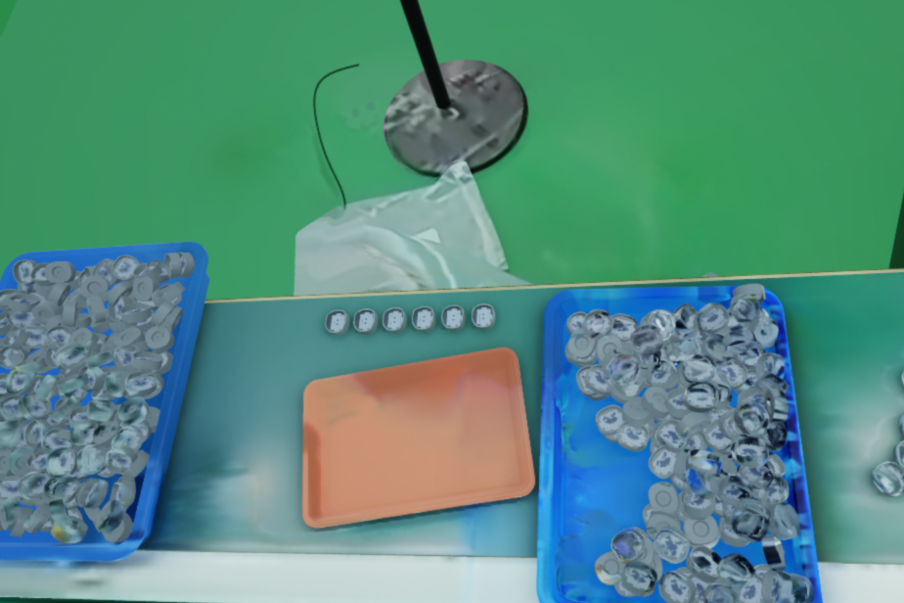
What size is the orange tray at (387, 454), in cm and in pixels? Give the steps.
Physical span ≈ 24.0 cm
Edges: (303, 454), (526, 419)
Apparent span = √((526 - 303)² + (454 - 419)²) = 226 px
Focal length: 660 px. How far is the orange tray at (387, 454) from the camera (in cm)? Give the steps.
Depth = focal length · physical span / apparent span = 660 · 24.0 / 226 = 70.1 cm
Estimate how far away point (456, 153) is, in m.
1.75
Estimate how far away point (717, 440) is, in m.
0.63
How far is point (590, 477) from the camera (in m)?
0.66
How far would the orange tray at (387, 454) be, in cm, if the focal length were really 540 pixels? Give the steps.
Depth = focal length · physical span / apparent span = 540 · 24.0 / 226 = 57.3 cm
